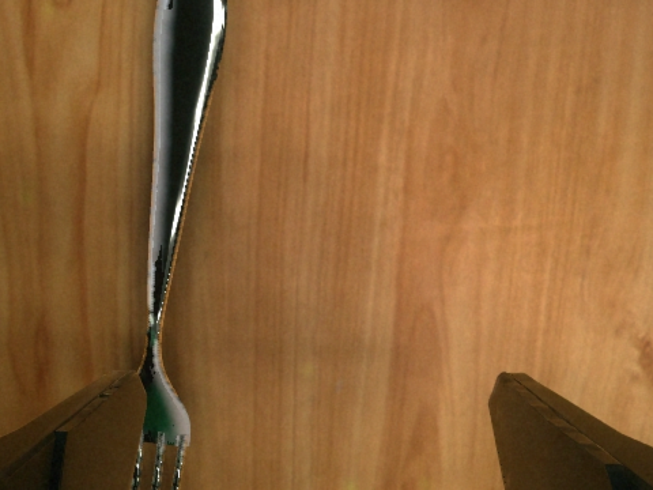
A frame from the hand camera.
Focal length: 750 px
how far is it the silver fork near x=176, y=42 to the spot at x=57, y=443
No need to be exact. approximately 10 cm
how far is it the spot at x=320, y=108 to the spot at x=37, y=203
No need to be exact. approximately 8 cm
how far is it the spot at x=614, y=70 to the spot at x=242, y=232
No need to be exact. approximately 10 cm
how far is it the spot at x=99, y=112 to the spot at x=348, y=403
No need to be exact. approximately 10 cm
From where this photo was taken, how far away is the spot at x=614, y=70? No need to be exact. approximately 18 cm
